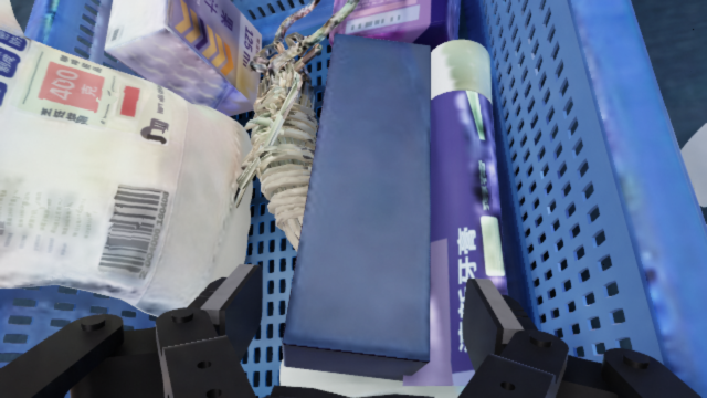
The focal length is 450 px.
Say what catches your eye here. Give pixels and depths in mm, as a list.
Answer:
- dark blue box (354,220): 178 mm

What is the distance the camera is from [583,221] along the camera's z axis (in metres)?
0.15

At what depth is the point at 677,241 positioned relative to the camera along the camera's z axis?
4.40 inches

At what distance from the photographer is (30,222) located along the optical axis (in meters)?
0.18

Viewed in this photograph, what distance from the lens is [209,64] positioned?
25.2cm

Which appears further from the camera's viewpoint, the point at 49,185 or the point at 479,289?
the point at 49,185

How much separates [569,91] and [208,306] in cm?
13.1

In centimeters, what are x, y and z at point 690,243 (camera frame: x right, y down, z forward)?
(8.3, 1.1, 11.1)

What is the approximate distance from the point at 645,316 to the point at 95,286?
203 millimetres

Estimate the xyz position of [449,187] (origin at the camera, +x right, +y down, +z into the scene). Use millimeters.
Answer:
(42, -5, 198)

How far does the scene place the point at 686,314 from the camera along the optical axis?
0.11m

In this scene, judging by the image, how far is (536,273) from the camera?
0.650ft

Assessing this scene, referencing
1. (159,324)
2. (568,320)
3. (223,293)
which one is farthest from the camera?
(568,320)

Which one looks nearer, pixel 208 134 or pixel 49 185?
pixel 49 185

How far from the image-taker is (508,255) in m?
0.22

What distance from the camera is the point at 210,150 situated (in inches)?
9.34

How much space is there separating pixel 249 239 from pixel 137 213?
0.08m

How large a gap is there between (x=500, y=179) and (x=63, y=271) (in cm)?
20.4
